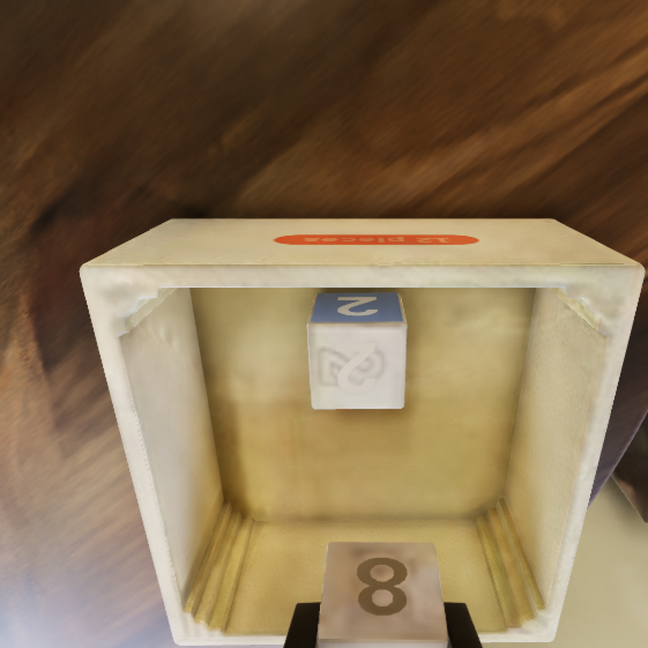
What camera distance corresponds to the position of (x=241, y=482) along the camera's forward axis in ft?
0.687

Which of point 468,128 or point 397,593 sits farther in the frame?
point 468,128

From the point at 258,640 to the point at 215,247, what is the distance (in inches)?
5.14

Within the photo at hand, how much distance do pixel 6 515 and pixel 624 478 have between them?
0.916 meters

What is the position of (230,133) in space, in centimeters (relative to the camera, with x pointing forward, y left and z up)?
(16.8, 2.8, 5.9)

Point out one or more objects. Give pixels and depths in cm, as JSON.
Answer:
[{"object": "number block", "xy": [357, 337], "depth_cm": 15.0}]

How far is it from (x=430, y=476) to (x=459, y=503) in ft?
0.064

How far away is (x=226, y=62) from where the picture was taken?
161 millimetres

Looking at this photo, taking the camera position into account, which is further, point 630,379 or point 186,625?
point 630,379

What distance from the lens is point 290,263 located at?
0.119 m

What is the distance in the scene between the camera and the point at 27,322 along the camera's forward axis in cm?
19.7

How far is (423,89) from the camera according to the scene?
15.9cm

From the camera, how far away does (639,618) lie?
2.334 ft

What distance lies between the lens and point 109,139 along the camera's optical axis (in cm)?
17.2

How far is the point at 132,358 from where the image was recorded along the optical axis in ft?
0.442

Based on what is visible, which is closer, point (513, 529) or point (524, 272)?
point (524, 272)

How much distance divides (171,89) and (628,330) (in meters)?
0.147

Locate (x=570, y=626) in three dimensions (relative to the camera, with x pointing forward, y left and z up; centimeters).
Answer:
(70.5, -37.4, -45.9)
